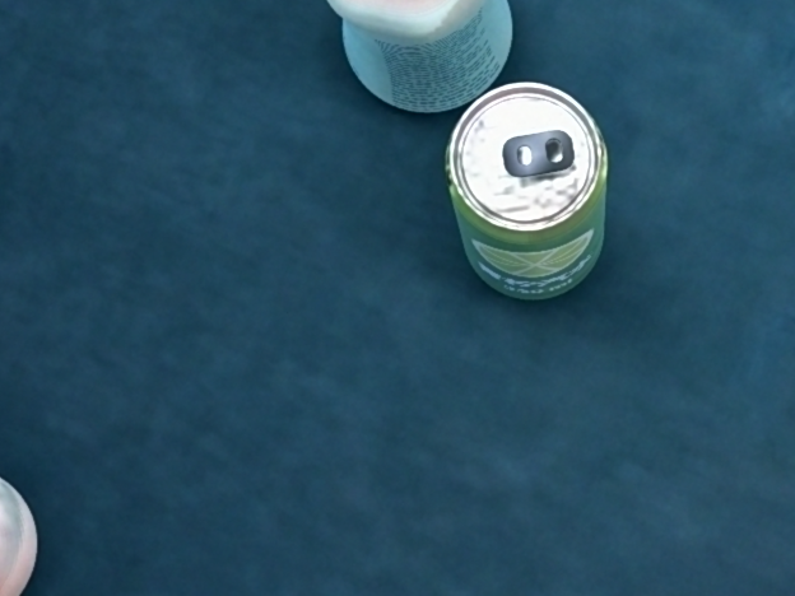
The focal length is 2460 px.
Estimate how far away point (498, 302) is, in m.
0.984
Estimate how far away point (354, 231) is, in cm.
98.6
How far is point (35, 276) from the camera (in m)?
0.975
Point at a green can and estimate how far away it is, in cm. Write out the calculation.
Location: (540, 181)
Opposite edges: (449, 191), (606, 191)
Span in pixels = 606 - 449 = 157 px
Actual span ≈ 5.4 cm
Depth = focal length · actual span / span in pixels = 2460 · 5.4 / 157 = 84.6 cm
